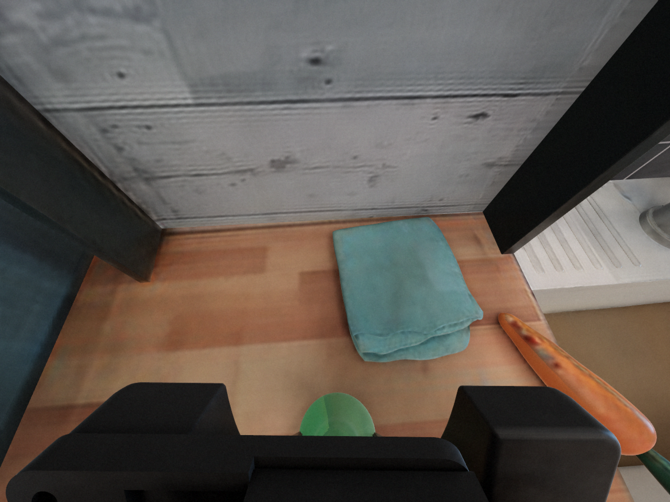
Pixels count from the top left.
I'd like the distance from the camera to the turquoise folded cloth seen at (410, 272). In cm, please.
21.4
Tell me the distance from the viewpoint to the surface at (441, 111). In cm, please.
15.8
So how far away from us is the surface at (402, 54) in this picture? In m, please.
0.130
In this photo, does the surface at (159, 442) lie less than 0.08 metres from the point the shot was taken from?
Yes
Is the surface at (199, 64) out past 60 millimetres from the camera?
Yes
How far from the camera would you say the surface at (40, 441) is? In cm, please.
16.5
